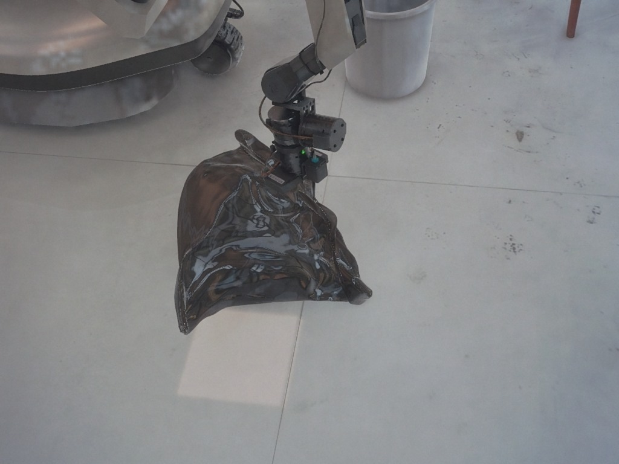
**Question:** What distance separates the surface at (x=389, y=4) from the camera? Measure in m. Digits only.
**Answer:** 1.93

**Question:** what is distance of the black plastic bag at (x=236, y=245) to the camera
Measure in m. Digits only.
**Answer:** 1.43

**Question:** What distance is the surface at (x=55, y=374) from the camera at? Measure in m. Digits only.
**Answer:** 1.46

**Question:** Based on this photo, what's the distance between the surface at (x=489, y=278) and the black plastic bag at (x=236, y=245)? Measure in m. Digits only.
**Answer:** 0.48

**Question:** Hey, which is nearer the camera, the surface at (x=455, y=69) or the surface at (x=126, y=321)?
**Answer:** surface at (x=126, y=321)

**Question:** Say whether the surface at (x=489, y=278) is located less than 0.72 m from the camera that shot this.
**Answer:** no

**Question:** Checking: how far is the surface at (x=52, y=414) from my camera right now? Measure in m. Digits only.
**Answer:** 1.41

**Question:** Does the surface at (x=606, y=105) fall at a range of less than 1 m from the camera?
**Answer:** no

